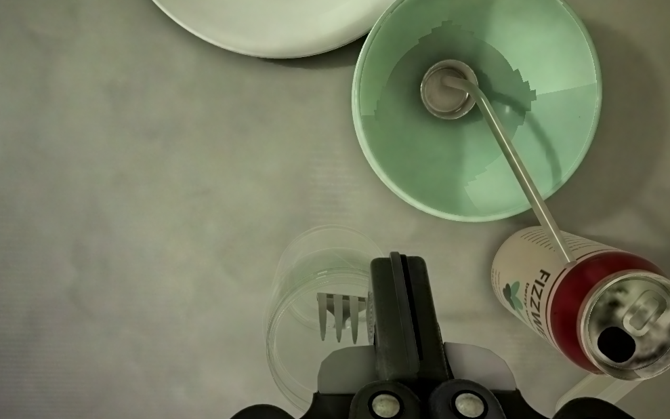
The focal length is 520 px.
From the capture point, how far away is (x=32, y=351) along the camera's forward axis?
361mm

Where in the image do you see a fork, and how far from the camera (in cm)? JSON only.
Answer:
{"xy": [331, 304], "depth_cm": 22.6}

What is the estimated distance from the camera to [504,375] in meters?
0.10

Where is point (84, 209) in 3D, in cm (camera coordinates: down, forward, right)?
(0.0, 35.1, -16.8)

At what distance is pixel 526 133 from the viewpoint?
336 mm

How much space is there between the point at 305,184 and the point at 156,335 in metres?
0.15

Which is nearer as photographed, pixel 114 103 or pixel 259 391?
pixel 114 103

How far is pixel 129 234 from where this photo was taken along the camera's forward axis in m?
0.35

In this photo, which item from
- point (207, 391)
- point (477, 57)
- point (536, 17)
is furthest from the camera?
point (207, 391)

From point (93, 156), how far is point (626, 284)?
32.4 centimetres

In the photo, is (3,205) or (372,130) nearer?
(372,130)

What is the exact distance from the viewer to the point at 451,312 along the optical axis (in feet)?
1.21

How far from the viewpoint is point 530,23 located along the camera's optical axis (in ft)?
1.02

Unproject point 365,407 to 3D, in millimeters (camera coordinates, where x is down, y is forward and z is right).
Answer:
(31, 82, 5)

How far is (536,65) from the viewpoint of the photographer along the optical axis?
0.33m

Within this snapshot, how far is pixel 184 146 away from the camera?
1.146 feet

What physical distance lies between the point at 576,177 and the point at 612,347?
0.479 feet

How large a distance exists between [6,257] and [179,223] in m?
0.12
